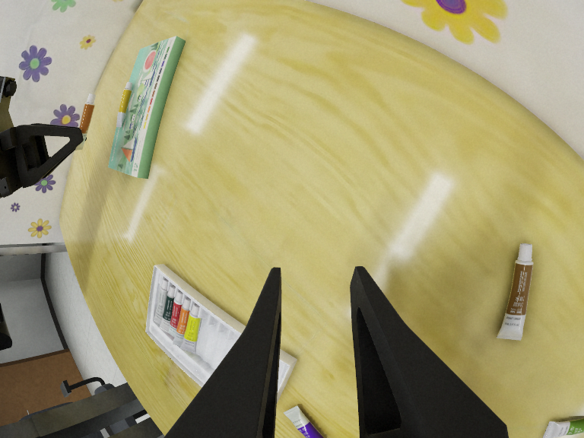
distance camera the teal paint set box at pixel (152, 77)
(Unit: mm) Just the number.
285
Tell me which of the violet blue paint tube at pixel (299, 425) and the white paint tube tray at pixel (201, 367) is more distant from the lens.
white paint tube tray
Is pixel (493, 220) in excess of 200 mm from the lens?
No
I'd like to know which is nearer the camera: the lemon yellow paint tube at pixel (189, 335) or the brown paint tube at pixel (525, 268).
brown paint tube
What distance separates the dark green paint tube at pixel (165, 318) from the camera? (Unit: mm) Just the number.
271
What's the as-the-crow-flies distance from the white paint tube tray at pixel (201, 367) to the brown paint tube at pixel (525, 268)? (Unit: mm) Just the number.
291
